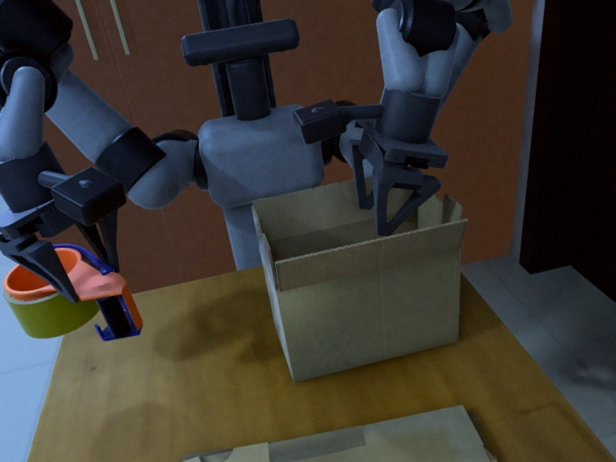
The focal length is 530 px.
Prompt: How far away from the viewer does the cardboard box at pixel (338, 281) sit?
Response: The range from the camera to the cardboard box at pixel (338, 281) is 53.6 centimetres.

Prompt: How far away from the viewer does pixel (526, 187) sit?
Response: The range from the camera to pixel (526, 187) is 180.8 centimetres.

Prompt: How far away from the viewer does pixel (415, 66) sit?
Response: The range from the camera to pixel (415, 66) is 48.5 centimetres.

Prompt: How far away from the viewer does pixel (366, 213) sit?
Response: The range from the camera to pixel (366, 213) is 62.6 centimetres.

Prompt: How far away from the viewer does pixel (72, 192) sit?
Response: The range from the camera to pixel (72, 192) is 41.8 centimetres.

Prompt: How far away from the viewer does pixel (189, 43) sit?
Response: The range from the camera to pixel (189, 43) is 78.3 centimetres.

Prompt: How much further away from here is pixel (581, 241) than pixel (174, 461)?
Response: Depth-wise, pixel (581, 241) exceeds pixel (174, 461) by 130.8 centimetres.

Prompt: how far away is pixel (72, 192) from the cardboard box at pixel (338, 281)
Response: The cardboard box at pixel (338, 281) and pixel (72, 192) sit about 26.1 centimetres from each other.

